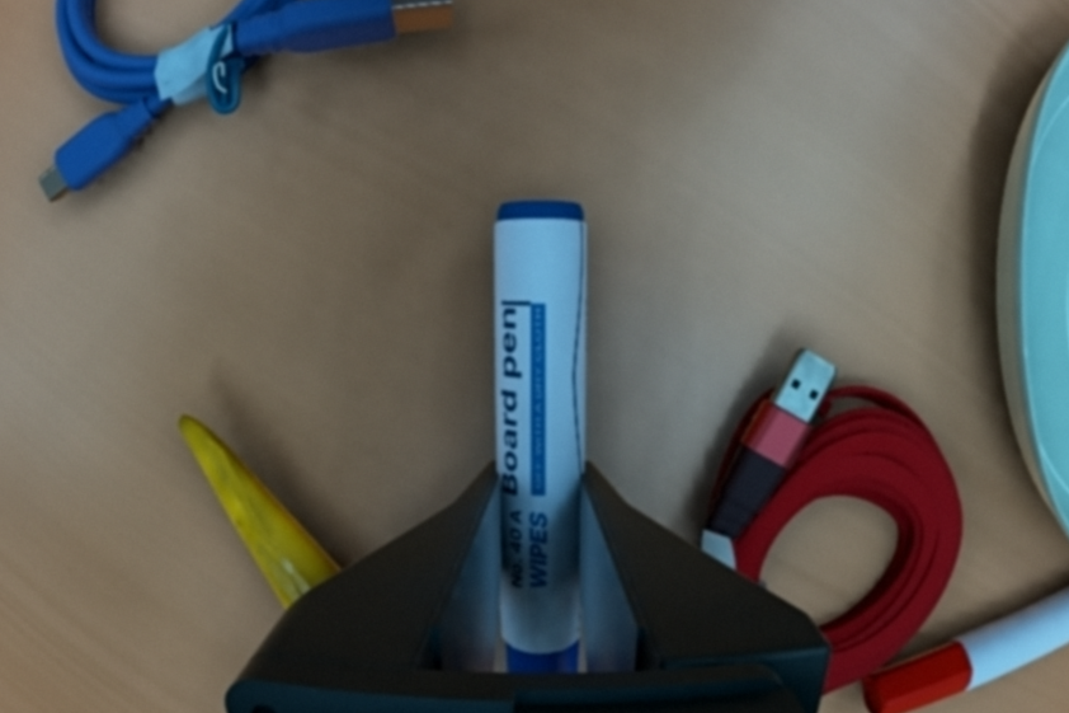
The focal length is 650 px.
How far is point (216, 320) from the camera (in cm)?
15.5
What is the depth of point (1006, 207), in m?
0.14
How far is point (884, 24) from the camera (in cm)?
14.8
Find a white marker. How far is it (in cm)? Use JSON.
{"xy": [1056, 624], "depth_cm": 15.0}
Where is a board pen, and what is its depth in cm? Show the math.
Pixel: (547, 402)
Opposite edges: (496, 427), (585, 427)
Span in pixels = 585 − 496 = 89 px
Physical span ≈ 1.8 cm
Distance = focal length × physical span / span in pixels = 650 × 1.8 / 89 = 13.1 cm
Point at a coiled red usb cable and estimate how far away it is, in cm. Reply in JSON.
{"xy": [833, 456], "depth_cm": 14.8}
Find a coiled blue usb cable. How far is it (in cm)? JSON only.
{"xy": [293, 32], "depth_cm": 12.6}
